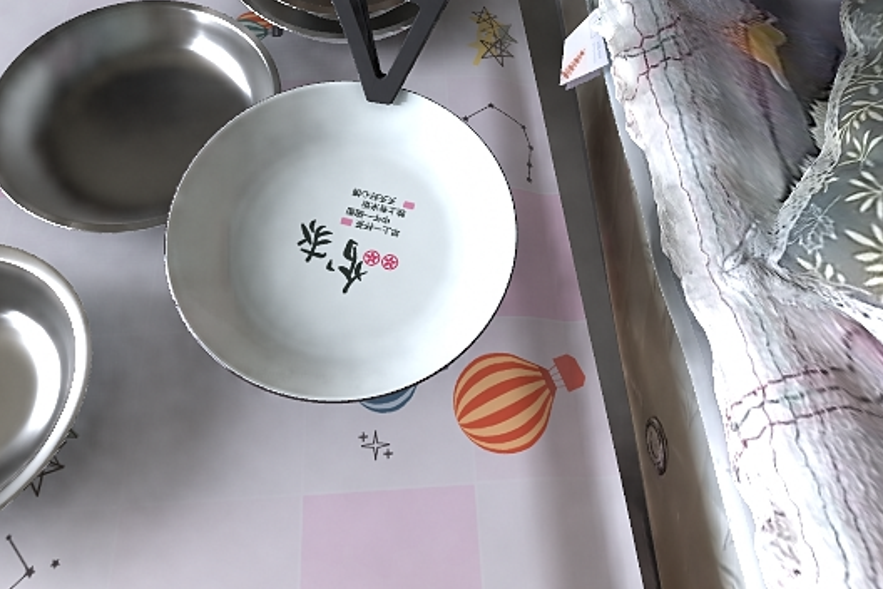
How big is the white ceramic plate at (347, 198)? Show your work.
Real size ~ 17.8 cm
Edge pixels: (163, 241), (518, 241)
Size in pixels = 518 - 163 = 355 px
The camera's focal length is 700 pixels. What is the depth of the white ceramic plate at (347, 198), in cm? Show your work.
Distance from the camera = focal length * real size / size in pixels = 700 * 17.8 / 355 = 35.1 cm
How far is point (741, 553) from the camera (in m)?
0.372
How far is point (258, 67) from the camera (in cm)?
49.2
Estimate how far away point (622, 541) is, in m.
0.399
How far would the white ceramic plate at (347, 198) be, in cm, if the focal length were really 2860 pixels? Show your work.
Distance from the camera = focal length * real size / size in pixels = 2860 * 17.8 / 355 = 143.4 cm
